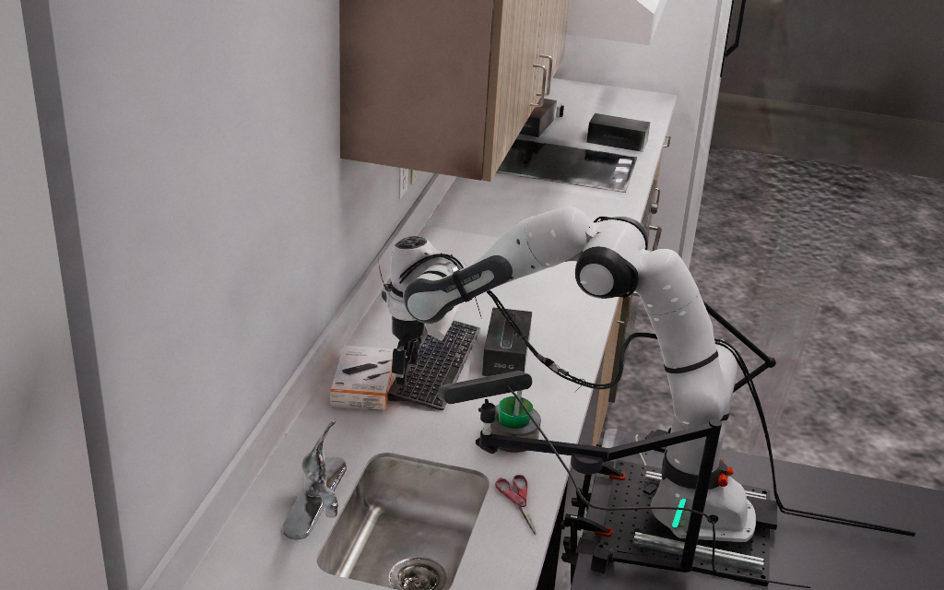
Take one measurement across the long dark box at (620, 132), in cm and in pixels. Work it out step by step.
Real span ≈ 21.1 cm
Edge pixels: (588, 127), (647, 137)
Apparent span = √((647 - 588)² + (137 - 127)²) = 60 px
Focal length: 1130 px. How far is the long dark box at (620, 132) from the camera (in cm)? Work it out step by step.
Depth = focal length · real span / apparent span = 1130 · 21.1 / 60 = 397.4 cm
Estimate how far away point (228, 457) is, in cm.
221.4
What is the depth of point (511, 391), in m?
2.020
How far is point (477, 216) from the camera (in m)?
3.456
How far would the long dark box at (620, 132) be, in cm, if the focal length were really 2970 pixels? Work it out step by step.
Depth = focal length · real span / apparent span = 2970 · 21.1 / 60 = 1044.5 cm
